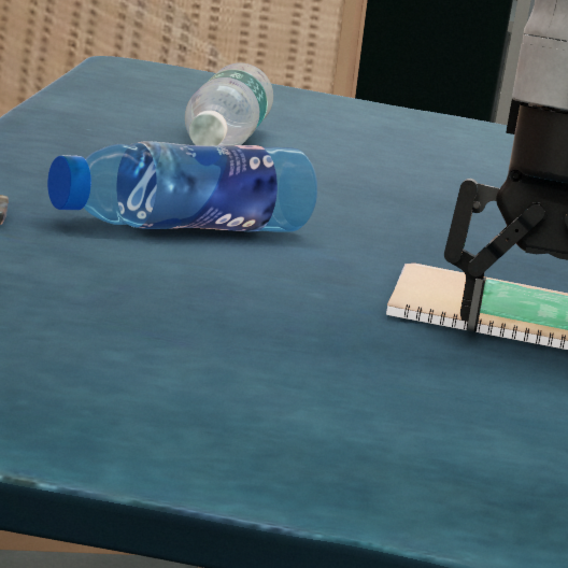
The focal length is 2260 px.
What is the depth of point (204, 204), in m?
1.74
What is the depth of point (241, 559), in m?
1.16
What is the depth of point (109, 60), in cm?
250.0
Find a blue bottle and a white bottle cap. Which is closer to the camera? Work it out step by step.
Blue bottle: at (188, 198), depth ~ 172.7 cm
White bottle cap: at (210, 130), depth ~ 200.8 cm
Comparison: 172.7 < 200.8
Closer to the camera: blue bottle
